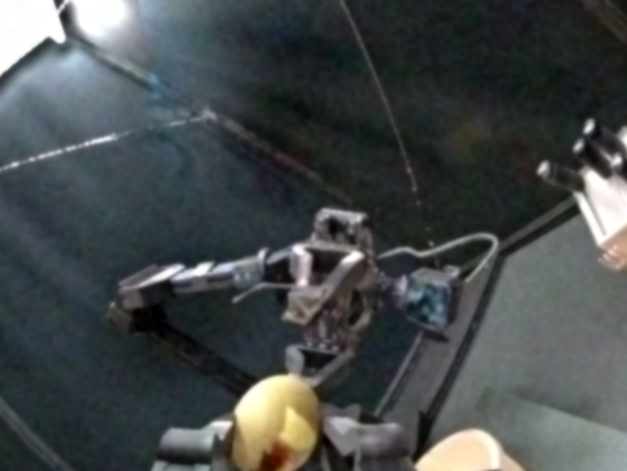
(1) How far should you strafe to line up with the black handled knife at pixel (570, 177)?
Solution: right: 8.8 inches
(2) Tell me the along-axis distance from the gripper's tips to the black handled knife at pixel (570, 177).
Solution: 1.5 inches
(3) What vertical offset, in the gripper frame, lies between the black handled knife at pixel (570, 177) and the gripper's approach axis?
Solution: up: 5.5 inches
